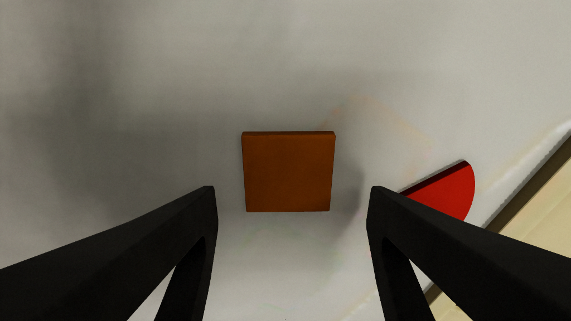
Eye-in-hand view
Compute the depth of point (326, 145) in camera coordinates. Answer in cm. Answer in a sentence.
The depth of point (326, 145) is 8.8cm.
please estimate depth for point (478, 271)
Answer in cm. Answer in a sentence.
As far as I can tell, point (478, 271) is 4.2cm from the camera.
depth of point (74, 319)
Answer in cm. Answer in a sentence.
Looking through the camera, point (74, 319) is about 3.3cm away.
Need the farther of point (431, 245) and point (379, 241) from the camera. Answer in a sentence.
Checking point (431, 245) against point (379, 241), the farther from the camera turns out to be point (379, 241).
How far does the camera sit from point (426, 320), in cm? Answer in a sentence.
From the lens, point (426, 320) is about 6.9cm away.
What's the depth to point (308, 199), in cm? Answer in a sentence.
The camera is separated from point (308, 199) by 9.6cm.
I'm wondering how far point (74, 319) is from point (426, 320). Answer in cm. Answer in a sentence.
Between point (426, 320) and point (74, 319), the distance is 6.6cm.
